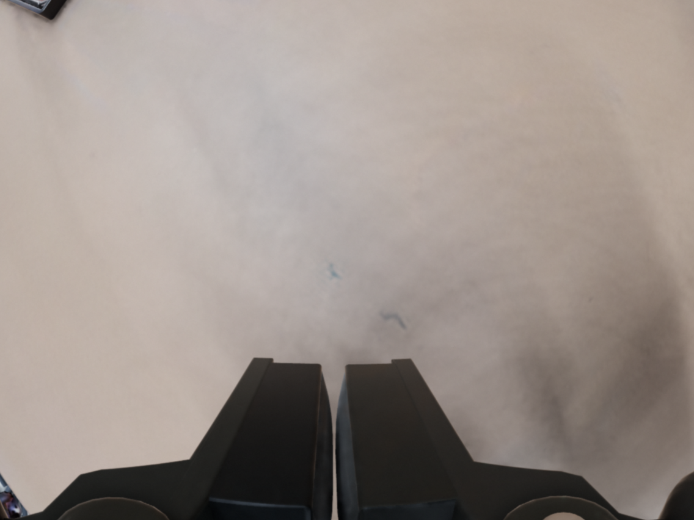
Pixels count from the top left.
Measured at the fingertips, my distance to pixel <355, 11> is 175 mm.
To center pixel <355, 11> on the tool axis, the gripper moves 12 mm to the right and 149 mm up.
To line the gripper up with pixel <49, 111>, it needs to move 167 mm to the left.
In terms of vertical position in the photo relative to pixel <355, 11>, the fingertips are further down.
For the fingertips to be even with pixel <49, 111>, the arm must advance 94 mm.
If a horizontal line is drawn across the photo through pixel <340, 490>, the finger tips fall above it.
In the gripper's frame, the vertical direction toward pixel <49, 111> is up.
